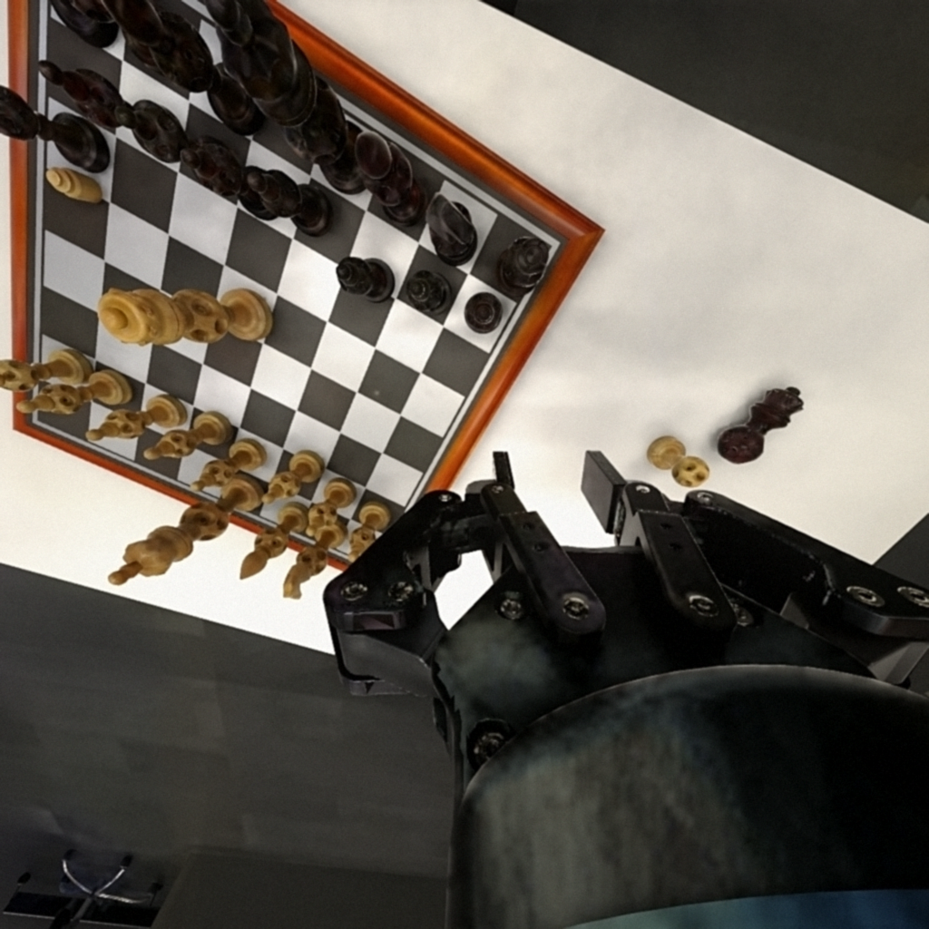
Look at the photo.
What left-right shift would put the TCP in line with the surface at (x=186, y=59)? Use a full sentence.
To be in line with the surface at (x=186, y=59), the fingertips should slide 0.173 meters left.
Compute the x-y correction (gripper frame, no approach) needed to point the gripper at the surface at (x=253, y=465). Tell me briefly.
Move the gripper 0.225 meters left and 0.052 meters down.
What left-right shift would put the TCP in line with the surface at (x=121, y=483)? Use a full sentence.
To be in line with the surface at (x=121, y=483), the fingertips should slide 0.385 meters left.
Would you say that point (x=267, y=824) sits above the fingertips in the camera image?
No.
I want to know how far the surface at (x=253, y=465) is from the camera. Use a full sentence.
Measured from the camera, the surface at (x=253, y=465) is 0.300 meters away.
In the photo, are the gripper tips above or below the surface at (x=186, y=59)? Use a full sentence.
In the photo, the gripper tips are below the surface at (x=186, y=59).
